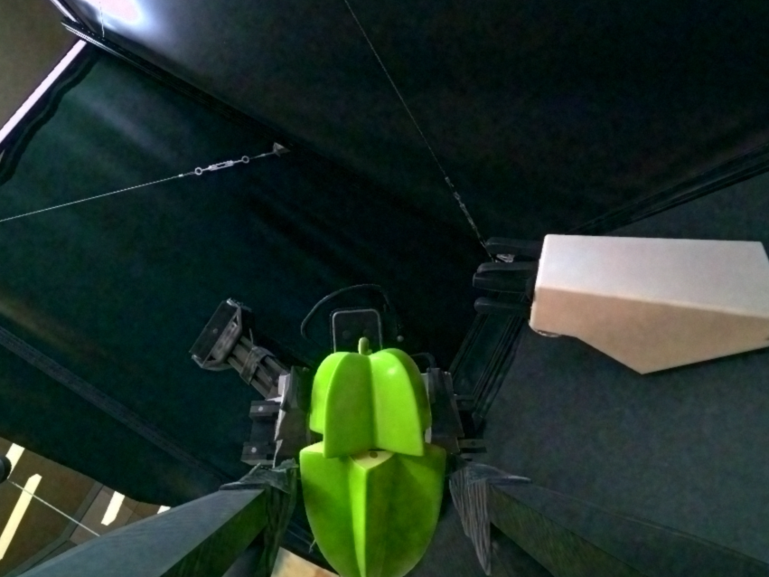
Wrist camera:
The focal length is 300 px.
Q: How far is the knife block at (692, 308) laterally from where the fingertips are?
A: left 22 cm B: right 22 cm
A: B
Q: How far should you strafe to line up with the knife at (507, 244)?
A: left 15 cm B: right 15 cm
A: B
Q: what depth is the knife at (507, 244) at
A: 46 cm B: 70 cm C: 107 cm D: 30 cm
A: D
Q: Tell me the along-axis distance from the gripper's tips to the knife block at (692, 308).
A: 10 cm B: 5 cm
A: A
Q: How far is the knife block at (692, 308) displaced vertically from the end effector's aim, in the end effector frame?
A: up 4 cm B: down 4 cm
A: A
